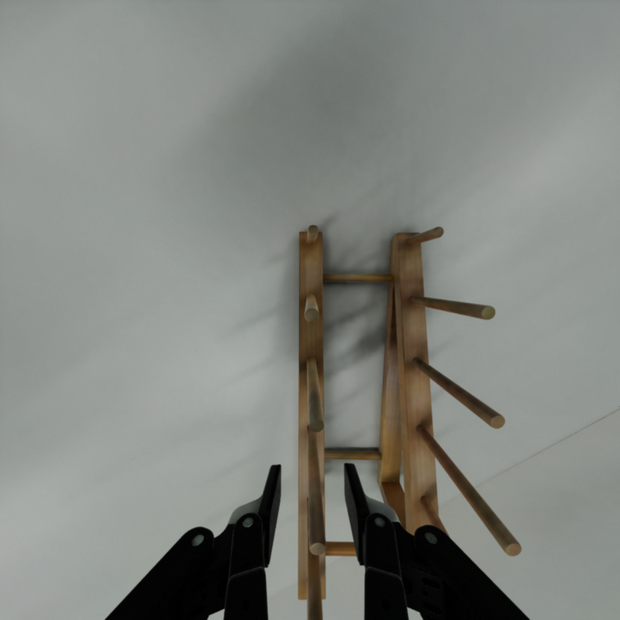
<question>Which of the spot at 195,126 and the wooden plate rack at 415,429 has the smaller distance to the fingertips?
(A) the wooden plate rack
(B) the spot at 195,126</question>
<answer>A</answer>
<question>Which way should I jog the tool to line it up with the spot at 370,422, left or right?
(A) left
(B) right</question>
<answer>B</answer>
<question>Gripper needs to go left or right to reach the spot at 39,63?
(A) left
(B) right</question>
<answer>A</answer>
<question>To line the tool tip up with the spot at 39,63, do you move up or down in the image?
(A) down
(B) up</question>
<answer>B</answer>
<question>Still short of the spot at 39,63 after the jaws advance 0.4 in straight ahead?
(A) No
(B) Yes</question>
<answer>B</answer>
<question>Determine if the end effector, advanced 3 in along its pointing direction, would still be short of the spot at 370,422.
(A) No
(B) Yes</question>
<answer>B</answer>
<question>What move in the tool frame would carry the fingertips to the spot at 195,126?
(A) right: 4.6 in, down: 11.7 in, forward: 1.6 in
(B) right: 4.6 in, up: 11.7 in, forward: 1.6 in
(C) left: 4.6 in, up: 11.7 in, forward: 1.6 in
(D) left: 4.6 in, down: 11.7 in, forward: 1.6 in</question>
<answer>C</answer>
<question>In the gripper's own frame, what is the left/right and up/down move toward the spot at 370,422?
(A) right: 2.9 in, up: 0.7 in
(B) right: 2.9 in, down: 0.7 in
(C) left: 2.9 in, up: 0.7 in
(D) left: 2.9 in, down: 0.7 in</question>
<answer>B</answer>
